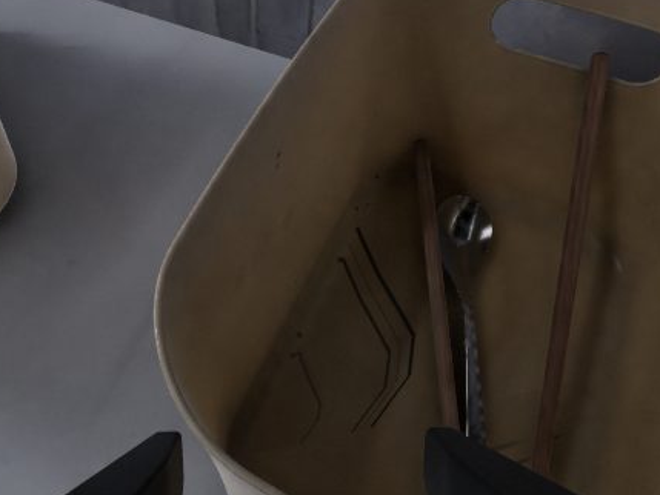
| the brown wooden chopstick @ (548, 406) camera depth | 26.2 centimetres |
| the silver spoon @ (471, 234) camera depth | 35.1 centimetres |
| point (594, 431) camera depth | 29.5 centimetres |
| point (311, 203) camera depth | 28.0 centimetres |
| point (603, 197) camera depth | 34.4 centimetres |
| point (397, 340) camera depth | 31.5 centimetres |
